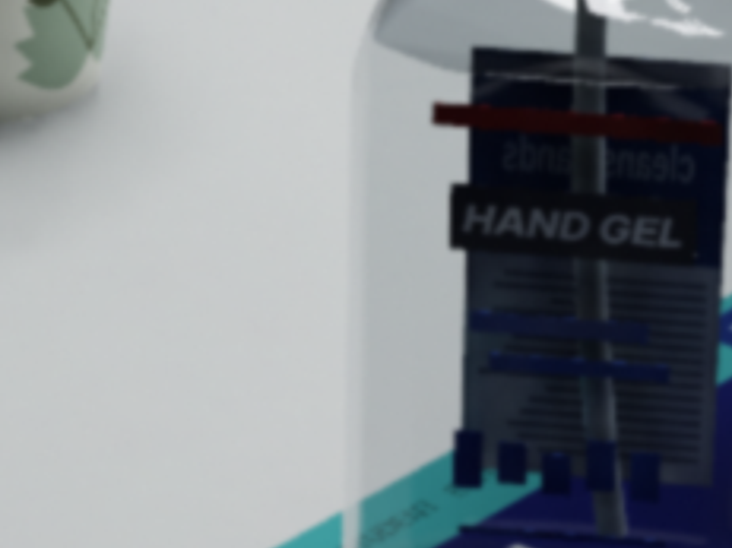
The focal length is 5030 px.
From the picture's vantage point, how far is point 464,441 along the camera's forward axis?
72.8 centimetres

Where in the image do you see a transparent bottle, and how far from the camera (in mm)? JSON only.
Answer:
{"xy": [556, 182], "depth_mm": 709}

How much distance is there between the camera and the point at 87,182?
1000 mm

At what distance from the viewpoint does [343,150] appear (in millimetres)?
1016

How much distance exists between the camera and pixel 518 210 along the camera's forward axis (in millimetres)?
712

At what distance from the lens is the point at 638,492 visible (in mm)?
728

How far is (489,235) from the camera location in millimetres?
714

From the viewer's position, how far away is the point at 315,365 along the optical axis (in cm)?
93.0

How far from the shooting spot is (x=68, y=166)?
1.01m
